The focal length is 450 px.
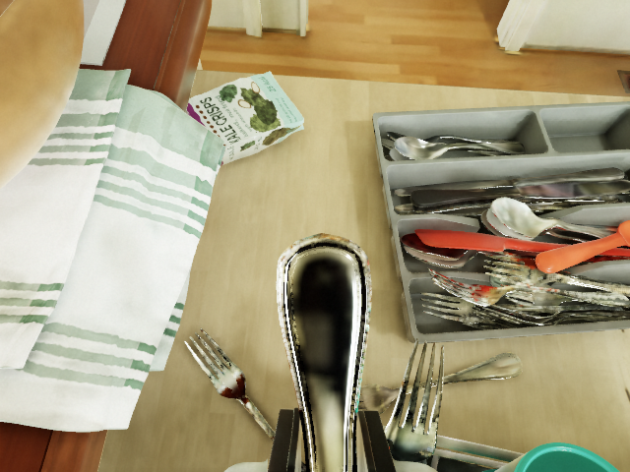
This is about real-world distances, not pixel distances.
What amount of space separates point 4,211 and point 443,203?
388 millimetres

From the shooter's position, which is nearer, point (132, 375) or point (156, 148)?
point (132, 375)

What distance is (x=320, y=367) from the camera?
0.403 ft

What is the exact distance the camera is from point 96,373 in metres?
0.259

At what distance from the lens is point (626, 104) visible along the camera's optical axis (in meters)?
0.513

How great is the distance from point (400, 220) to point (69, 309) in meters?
0.294

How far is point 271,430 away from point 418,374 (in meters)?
0.194

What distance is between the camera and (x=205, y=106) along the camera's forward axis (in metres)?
0.499

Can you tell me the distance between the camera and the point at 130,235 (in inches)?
11.68

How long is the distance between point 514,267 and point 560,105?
20.9 cm

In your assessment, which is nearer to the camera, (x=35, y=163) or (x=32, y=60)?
(x=32, y=60)

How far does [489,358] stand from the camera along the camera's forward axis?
426 mm

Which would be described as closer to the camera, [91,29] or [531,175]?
[91,29]

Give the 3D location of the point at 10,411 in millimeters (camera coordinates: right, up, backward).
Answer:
(-165, -95, -243)

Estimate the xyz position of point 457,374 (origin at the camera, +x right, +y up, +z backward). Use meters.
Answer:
(0.131, -0.127, -0.413)

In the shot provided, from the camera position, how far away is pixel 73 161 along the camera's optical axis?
1.006 ft

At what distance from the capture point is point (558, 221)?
0.454 m
